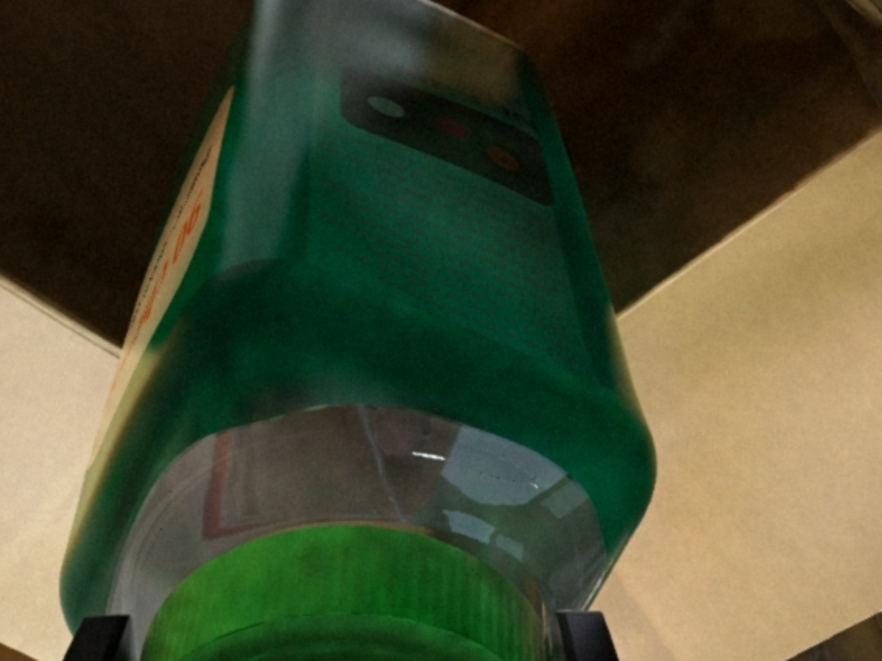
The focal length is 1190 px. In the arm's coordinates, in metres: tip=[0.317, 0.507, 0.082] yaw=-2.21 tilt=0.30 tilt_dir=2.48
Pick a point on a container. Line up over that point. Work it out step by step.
Container: at (396, 189)
Spot straight below the gripper: (362, 274)
Offset right in the image ≈ 0.008 m
Offset up in the image ≈ 0.043 m
Image right, in the arm's axes = (cos(yaw), sin(yaw)) = (cos(-2.21), sin(-2.21)) = (-0.597, -0.803)
Image up, in the arm's axes = (-sin(yaw), cos(yaw)) = (0.803, -0.597)
Move = offset right × image right + offset up × image up = 0.008 × (-0.597, -0.803) + 0.043 × (0.803, -0.597) = (0.030, -0.032) m
Target = tip + move = (0.317, 0.507) + (0.030, -0.032) = (0.347, 0.475) m
Length of the move = √(0.030² + (-0.032)²) = 0.044 m
Already lined up (within 0.02 m)? 0.044 ≥ 0.02, so no
